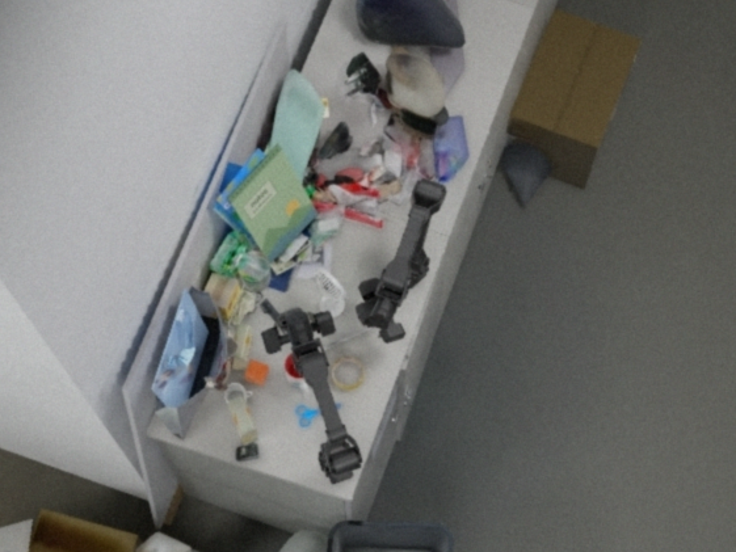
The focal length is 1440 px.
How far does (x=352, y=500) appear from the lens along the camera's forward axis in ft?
12.92

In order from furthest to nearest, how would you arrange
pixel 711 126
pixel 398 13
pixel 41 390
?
1. pixel 711 126
2. pixel 398 13
3. pixel 41 390

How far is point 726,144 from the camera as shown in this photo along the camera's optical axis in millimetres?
5205

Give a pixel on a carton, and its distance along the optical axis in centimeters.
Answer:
[570, 125], 485.7 centimeters

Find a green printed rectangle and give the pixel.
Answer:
(281, 205)

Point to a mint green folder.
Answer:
(303, 129)

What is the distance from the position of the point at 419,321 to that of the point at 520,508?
95.6 cm

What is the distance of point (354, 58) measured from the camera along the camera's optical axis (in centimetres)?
427.0

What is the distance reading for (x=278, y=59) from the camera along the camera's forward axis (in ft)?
13.93

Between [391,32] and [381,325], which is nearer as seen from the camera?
[381,325]

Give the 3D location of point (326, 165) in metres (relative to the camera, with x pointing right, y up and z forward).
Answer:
(-0.123, 0.323, 4.237)

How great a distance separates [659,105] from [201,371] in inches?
85.32

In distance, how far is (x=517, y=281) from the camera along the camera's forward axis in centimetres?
501.6

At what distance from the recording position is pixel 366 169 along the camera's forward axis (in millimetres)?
4219

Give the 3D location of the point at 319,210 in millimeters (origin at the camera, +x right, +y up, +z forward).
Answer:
(-140, 189, 4164)

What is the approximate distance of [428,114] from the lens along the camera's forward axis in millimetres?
4187

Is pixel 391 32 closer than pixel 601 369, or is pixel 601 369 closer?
pixel 391 32

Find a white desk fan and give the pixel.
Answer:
(337,298)

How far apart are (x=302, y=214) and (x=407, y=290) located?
481mm

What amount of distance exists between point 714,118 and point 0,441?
2.75 m

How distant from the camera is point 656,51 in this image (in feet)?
17.53
